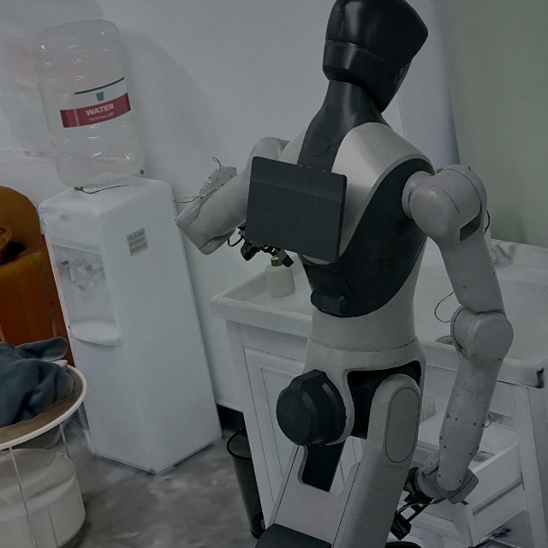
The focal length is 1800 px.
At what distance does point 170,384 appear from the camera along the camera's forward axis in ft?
17.909

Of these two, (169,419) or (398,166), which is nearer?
(398,166)

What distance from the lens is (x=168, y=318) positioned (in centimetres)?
541.5

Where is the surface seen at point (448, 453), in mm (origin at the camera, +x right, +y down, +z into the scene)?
(352, 362, 3644)

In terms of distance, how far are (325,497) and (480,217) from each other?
681 millimetres

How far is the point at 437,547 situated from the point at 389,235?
39.23 inches

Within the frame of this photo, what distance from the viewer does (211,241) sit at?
402.2 cm

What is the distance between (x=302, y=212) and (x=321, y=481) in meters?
0.666

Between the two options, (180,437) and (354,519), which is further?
(180,437)

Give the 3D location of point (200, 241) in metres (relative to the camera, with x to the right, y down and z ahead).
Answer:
(-0.163, -0.074, 4.027)

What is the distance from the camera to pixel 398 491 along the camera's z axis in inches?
148.11

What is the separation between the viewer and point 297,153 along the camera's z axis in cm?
364.6

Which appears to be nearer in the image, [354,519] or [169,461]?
[354,519]

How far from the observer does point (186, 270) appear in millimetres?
5437

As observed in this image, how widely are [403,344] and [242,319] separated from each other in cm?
79.9

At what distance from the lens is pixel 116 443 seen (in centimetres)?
555.9

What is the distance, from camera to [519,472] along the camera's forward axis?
3.955m
